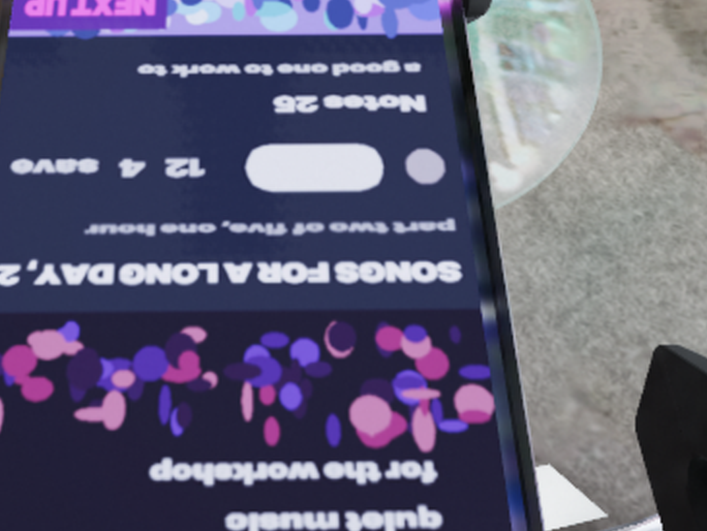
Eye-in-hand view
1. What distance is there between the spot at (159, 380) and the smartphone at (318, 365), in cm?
1.9 cm.
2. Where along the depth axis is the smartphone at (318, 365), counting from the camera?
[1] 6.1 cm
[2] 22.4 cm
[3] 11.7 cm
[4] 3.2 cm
3
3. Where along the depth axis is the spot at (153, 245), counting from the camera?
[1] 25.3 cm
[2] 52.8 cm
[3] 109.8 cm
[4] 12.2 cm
4
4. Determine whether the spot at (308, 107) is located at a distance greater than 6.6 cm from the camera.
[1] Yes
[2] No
1
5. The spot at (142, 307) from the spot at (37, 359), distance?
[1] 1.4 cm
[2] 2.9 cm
1
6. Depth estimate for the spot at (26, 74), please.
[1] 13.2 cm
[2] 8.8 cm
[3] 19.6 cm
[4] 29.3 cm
1
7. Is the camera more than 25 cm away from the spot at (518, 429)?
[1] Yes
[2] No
2
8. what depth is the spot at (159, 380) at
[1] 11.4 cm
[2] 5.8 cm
1
